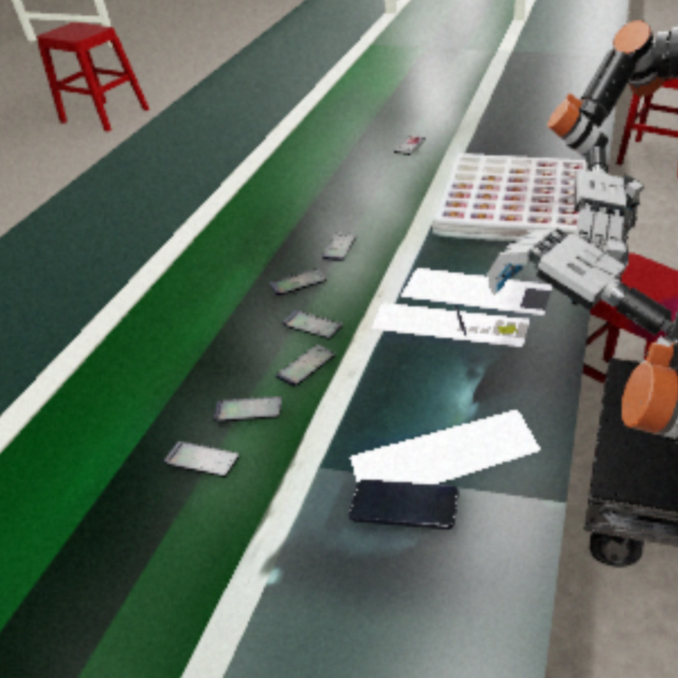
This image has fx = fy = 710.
depth at the spot at pixel [483, 638]: 89.4 cm
lens-to-white conveyor side rail @ [357, 357] distance: 141.3 cm
direct distance the white conveyor side rail @ [357, 357]–the green conveyor belt @ [100, 573]: 59.1 cm
distance from camera to the green conveyor belt @ [100, 573]: 109.0 cm
deeper object, the spot at pixel [77, 199] vs the spot at pixel [25, 591]: the spot at pixel [77, 199]
the smartphone @ [440, 498] z-depth: 108.3 cm
